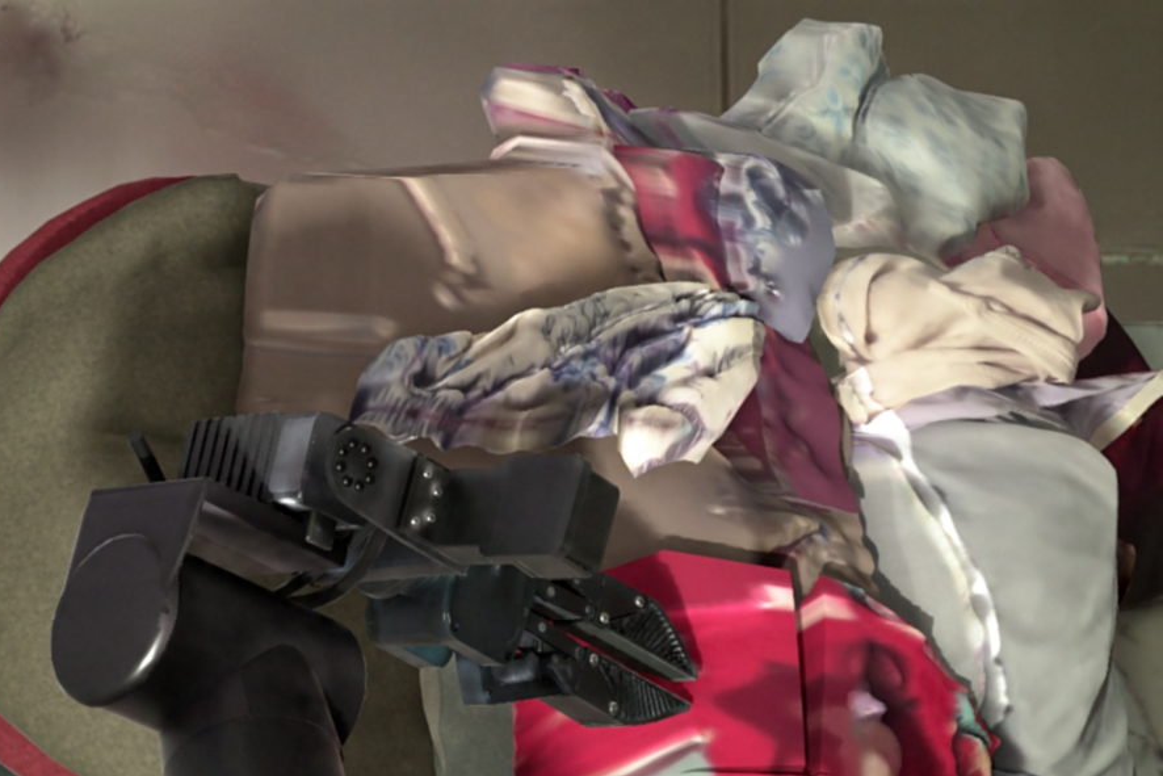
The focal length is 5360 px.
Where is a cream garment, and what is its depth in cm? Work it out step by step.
Pixel: (891, 307)
Opposite edges: (834, 346), (1097, 293)
Apparent size = sqrt((1097 - 834)**2 + (346 - 293)**2) = 268 px
Real size ~ 13.7 cm
Depth = focal length * real size / apparent size = 5360 * 13.7 / 268 = 274.0 cm
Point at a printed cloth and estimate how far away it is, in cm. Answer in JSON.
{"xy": [498, 394], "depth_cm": 254.1}
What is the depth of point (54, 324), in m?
2.640
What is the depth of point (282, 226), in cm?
264.0
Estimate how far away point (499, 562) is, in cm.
231.1
